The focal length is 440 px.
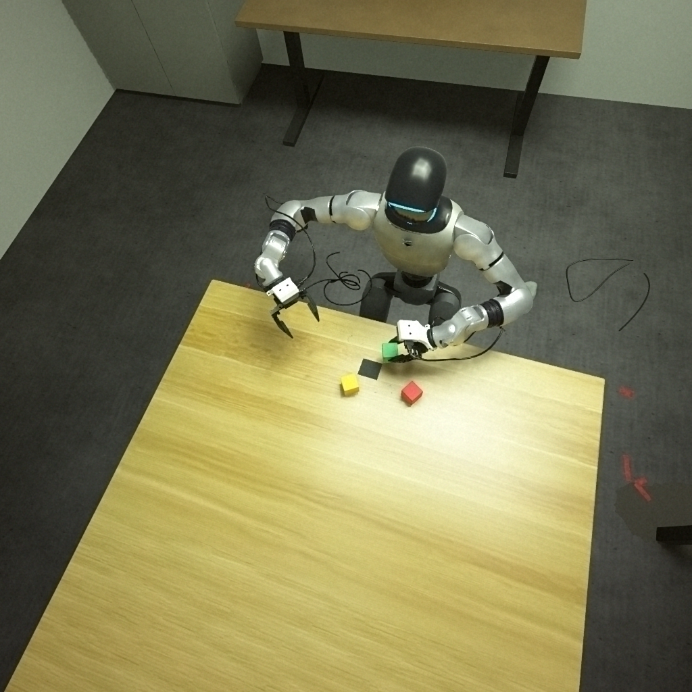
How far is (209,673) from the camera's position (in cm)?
96.2

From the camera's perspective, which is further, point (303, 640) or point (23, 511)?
point (23, 511)

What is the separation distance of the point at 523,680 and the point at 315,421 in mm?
711

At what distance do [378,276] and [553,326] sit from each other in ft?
3.559

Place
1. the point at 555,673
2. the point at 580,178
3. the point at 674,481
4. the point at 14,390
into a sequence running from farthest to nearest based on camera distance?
1. the point at 580,178
2. the point at 14,390
3. the point at 674,481
4. the point at 555,673

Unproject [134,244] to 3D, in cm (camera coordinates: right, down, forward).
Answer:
(-117.6, -56.1, 246.3)

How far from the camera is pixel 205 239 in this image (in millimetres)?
2441

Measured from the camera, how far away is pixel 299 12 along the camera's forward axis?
2005mm

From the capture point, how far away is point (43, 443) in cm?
203.0

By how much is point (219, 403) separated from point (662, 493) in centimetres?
173.8

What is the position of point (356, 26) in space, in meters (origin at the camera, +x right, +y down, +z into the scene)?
(0.046, -1.394, 1.933)

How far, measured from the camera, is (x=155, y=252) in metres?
2.431

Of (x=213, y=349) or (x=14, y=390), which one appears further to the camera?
(x=14, y=390)

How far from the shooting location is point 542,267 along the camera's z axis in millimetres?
2209

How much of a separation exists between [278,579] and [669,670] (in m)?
1.479

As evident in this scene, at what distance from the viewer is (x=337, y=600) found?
1000 millimetres

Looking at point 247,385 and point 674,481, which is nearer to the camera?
point 247,385

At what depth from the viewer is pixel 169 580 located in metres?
1.042

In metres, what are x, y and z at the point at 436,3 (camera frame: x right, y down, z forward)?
(0.400, -1.508, 1.955)

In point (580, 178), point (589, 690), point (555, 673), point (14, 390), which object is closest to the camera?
point (555, 673)

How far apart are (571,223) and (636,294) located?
0.488m

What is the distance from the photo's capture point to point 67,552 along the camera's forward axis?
6.002 feet

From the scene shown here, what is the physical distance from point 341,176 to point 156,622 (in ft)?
7.435
